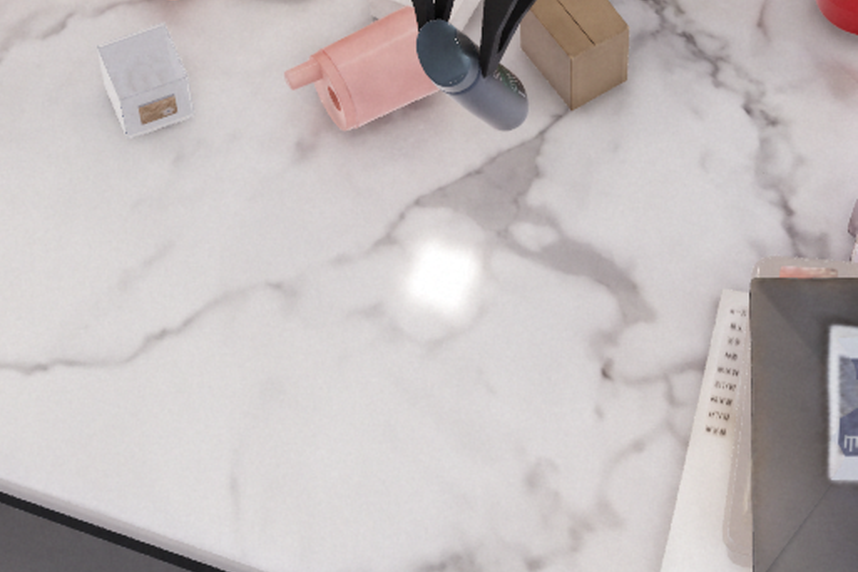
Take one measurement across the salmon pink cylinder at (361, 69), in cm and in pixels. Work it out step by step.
Physical size ≈ 5.1 cm
Edge pixels: (345, 37), (384, 114)
Size in the image = √((384 - 345)² + (114 - 37)²) = 86 px
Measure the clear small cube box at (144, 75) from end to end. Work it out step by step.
Physical size ≈ 5.9 cm
Edge pixels: (130, 33), (162, 126)
Size in the image = √((162 - 130)² + (126 - 33)²) = 98 px
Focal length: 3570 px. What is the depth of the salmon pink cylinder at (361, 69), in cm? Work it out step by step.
Distance = focal length × physical size / size in the image = 3570 × 5.1 / 86 = 211.7 cm
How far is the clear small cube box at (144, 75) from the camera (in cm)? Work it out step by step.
Distance = focal length × physical size / size in the image = 3570 × 5.9 / 98 = 214.9 cm
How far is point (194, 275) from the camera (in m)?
2.081
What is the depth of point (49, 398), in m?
2.045
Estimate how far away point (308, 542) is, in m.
1.982
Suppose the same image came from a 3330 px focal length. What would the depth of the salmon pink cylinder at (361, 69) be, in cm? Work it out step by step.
Distance = focal length × physical size / size in the image = 3330 × 5.1 / 86 = 197.5 cm
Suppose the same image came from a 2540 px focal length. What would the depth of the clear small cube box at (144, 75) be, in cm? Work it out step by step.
Distance = focal length × physical size / size in the image = 2540 × 5.9 / 98 = 152.9 cm
